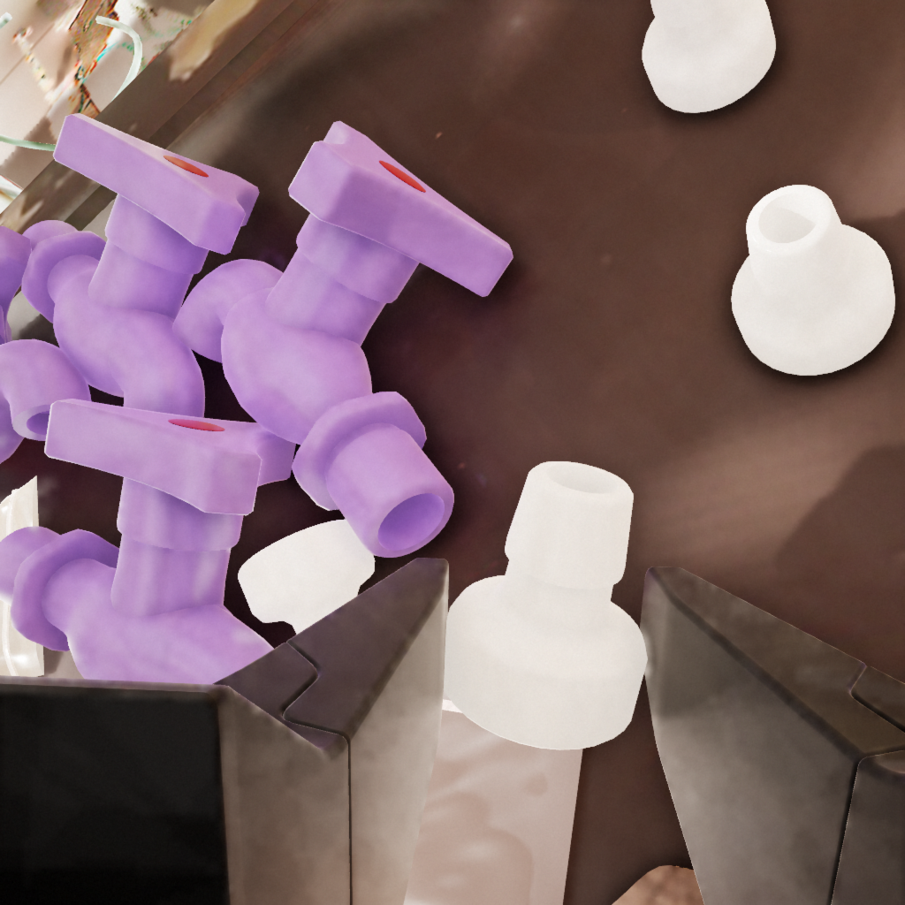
What distance is the white nozzle at (820, 324) from the robot's fingertips?
Answer: 6.7 cm
Left or right of the claw is the purple tap at (311, 397)?
Answer: left
From this vantage point, how far off is the purple tap at (311, 397)?
Answer: 16.9 cm
